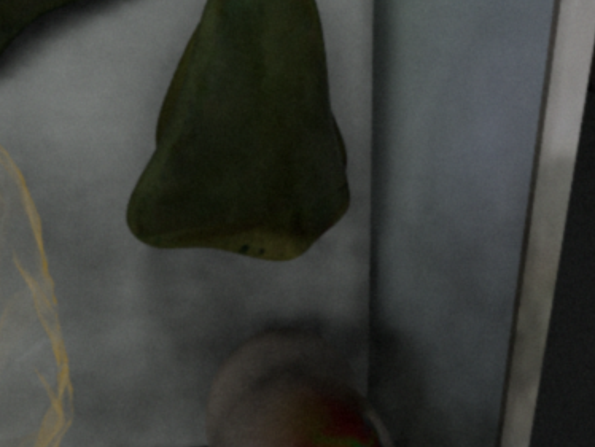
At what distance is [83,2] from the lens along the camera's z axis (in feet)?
0.558

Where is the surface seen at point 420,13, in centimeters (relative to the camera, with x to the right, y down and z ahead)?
(3.6, -6.1, 16.8)

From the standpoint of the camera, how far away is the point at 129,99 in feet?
0.595

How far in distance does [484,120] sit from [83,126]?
12.3cm

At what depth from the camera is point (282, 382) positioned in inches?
6.48

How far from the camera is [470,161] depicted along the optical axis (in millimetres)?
154

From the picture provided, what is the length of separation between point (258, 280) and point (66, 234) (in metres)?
0.070

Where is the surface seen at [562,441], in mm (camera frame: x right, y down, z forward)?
(709, 587, 1453)

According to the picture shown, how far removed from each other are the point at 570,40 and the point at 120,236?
0.487ft

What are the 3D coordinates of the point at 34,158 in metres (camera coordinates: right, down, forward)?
(-0.086, -0.021, 0.182)

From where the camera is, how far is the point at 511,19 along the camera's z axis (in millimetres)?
131

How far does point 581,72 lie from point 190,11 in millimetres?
113

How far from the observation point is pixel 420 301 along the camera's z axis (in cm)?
19.3

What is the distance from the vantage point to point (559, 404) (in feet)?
4.601

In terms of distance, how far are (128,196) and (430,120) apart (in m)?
0.103

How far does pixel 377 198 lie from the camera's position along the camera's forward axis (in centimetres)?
21.6

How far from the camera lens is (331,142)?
160mm

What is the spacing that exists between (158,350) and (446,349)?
0.358 feet
